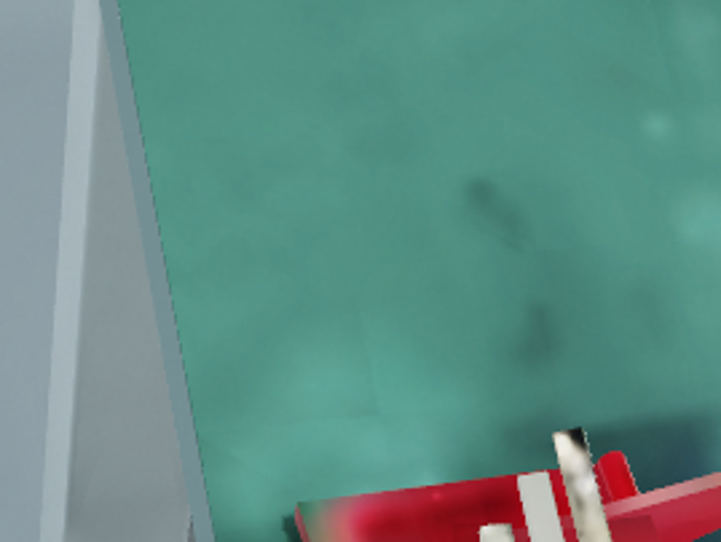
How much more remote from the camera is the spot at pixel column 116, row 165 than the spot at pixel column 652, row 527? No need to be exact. 0.5 meters.
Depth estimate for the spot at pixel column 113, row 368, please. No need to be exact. 1.7 meters.
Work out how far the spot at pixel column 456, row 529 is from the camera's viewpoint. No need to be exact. 1.2 meters.
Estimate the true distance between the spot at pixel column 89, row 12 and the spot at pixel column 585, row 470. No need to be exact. 0.4 meters.
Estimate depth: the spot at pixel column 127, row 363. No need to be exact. 1.7 meters.
